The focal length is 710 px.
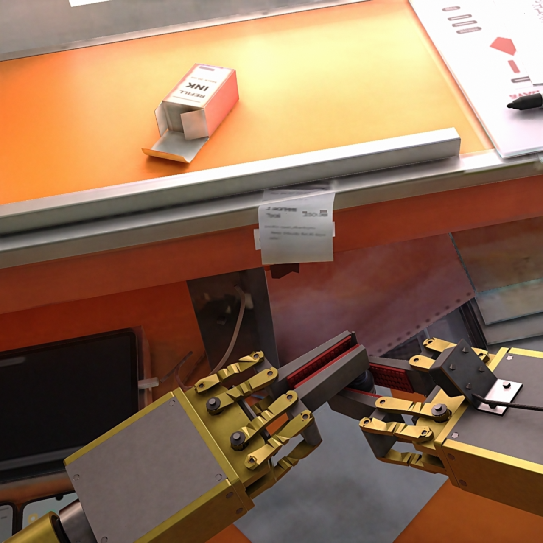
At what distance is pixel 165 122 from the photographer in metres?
0.613

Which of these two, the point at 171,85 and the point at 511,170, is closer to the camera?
the point at 511,170

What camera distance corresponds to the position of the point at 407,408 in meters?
0.473

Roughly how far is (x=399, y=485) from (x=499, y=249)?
262mm

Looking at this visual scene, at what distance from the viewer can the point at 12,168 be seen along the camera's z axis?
1.994 ft

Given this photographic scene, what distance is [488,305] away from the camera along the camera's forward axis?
0.711 metres

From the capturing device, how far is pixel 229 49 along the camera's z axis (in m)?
0.709

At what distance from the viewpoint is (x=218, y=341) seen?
2.401ft

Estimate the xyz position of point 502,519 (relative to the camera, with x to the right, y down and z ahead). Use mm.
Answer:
(217, 233, 672)

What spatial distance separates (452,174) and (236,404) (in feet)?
0.789

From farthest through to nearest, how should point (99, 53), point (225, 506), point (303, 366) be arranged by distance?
point (99, 53) → point (303, 366) → point (225, 506)

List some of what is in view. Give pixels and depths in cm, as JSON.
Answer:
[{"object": "long grey rail", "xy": [131, 192], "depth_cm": 54.3}, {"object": "white receipt", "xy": [293, 227], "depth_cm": 53.7}, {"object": "small ink box", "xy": [183, 110], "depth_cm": 59.7}]

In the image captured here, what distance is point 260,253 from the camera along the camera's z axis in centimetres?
58.3

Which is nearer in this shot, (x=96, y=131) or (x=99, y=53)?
(x=96, y=131)

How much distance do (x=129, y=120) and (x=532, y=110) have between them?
13.59 inches

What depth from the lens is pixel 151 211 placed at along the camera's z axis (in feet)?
1.809

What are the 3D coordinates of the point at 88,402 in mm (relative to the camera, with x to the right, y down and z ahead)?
(-191, 137, 746)

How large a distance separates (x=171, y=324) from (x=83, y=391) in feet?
0.510
